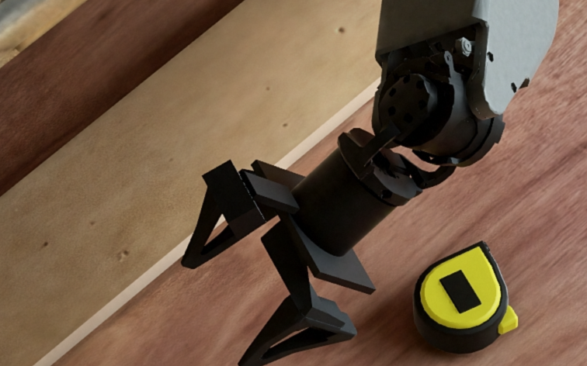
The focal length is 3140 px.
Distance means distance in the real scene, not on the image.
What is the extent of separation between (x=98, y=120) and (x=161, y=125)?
0.047 m

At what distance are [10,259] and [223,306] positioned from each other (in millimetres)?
159

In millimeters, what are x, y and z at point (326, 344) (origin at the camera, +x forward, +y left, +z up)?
(2148, -23, -111)

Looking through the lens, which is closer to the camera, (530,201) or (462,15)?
(462,15)

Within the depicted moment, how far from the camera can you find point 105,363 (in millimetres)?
2254

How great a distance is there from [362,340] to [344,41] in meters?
0.252

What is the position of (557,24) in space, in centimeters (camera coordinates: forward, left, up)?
(239.6, -20.1, 12.1)

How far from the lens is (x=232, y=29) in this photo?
93.92 inches

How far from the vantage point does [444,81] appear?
2.064m

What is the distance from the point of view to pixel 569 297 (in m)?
2.265

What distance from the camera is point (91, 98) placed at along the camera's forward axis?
237.9 cm

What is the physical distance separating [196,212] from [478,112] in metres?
0.305

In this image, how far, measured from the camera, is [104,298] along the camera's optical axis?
2262mm

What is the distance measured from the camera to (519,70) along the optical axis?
210.9 centimetres

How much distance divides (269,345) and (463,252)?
192 millimetres

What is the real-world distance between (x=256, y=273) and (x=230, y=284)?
0.070 ft

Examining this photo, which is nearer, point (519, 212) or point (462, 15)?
point (462, 15)

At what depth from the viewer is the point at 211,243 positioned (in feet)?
7.216

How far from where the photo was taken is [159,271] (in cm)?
228.8

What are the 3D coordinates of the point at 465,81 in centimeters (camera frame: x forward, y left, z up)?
(208.2, -11.4, 6.8)
